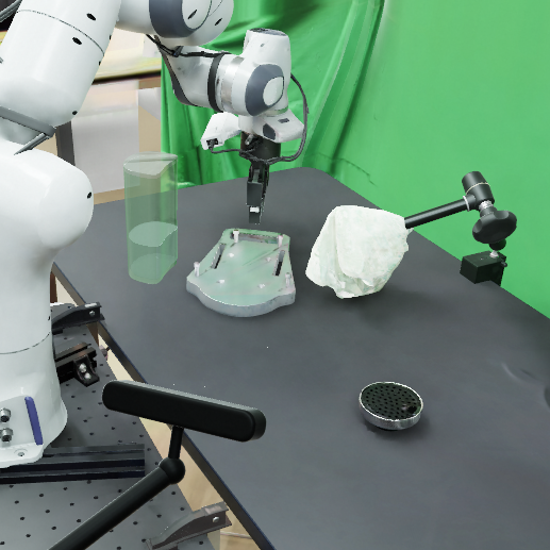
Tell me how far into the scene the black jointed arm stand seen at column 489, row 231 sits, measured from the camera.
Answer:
Looks like 144 cm.
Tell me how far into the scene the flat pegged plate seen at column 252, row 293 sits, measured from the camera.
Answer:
Looks like 154 cm.
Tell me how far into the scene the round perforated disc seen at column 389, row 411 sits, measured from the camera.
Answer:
Looks like 126 cm.
